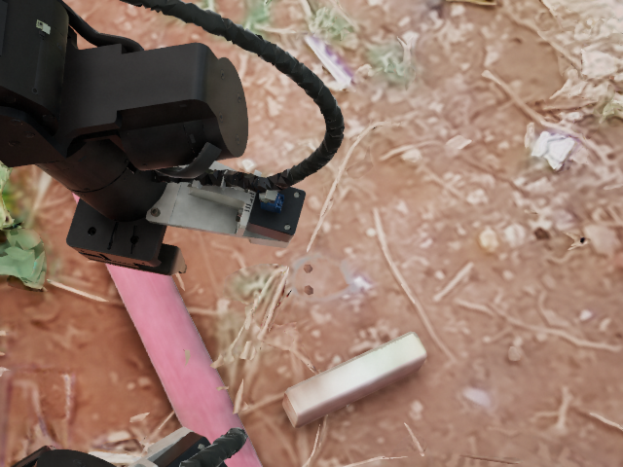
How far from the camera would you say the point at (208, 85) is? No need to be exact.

Looking through the camera, the point at (208, 85) is about 69cm away.

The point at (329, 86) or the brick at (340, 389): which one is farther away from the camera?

Of the point at (329, 86) and the brick at (340, 389), the camera is farther from the point at (329, 86).

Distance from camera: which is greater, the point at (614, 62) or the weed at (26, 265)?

Depth comparison of the point at (614, 62) and the weed at (26, 265): the farther is the point at (614, 62).

